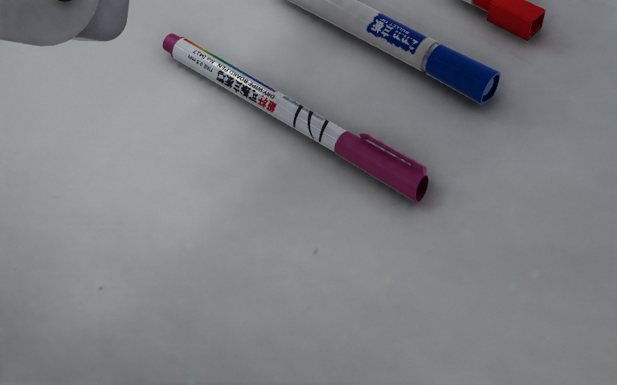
3D dist the white pen at (337, 11) to the purple pen cap at (415, 176):
0.11 m
depth at the purple pen cap at (415, 176):
0.37 m
range to the point at (311, 186):
0.38 m
camera range to the white pen at (337, 11):
0.43 m
distance the blue pen cap at (478, 87) to the point at (100, 342):
0.19 m
far object the point at (110, 2) vs the blue pen cap at (478, 87):
The blue pen cap at (478, 87)
the point at (578, 86) camera range:
0.42 m
